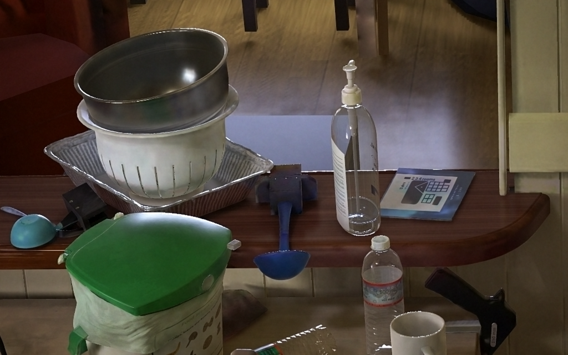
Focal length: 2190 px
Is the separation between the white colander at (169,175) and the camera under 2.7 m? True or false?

false

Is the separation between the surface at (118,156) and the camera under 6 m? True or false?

true

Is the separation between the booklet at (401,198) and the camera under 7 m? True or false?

true

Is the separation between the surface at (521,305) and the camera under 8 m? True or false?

true

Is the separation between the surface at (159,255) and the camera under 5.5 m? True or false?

true

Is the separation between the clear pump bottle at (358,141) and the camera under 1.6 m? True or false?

false

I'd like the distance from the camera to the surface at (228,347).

3.47 m

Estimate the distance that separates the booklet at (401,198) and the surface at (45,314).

0.62 m

